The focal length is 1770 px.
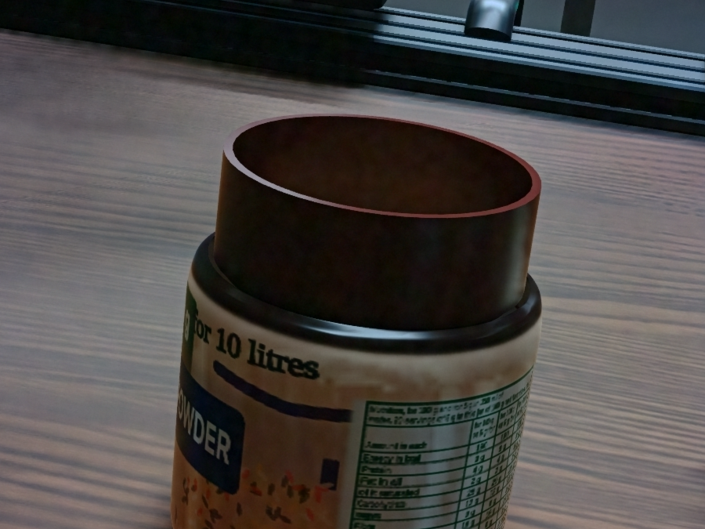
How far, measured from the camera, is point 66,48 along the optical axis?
2.254 feet

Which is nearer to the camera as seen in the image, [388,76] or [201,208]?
[201,208]

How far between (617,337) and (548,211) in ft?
0.33

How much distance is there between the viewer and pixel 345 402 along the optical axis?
307 mm

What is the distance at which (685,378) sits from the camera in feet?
1.50

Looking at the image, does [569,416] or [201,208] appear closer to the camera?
[569,416]

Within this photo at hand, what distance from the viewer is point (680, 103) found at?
678 mm

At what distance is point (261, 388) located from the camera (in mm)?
311

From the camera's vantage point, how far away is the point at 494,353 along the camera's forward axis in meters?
0.31

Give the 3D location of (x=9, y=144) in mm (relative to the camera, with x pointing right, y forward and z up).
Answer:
(-111, 570, 39)

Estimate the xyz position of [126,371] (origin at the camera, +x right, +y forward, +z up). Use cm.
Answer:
(-5.4, 42.1, -2.6)

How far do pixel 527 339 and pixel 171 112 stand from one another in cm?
32.5

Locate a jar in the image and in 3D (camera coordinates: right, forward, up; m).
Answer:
(307, 416), at (-0.008, 0.309, -0.027)

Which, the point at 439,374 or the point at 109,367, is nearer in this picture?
the point at 439,374

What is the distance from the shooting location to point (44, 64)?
0.66 metres

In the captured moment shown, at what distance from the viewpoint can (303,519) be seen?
0.32m

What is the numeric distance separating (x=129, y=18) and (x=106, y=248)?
0.23 m
